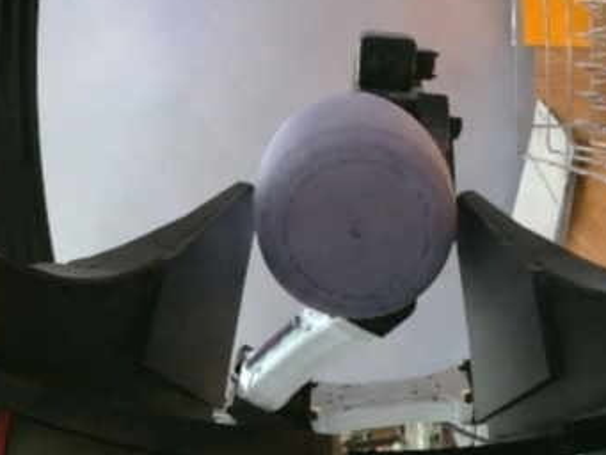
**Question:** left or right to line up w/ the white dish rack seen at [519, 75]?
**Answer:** Right.

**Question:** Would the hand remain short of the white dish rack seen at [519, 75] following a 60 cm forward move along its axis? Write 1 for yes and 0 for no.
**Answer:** 0

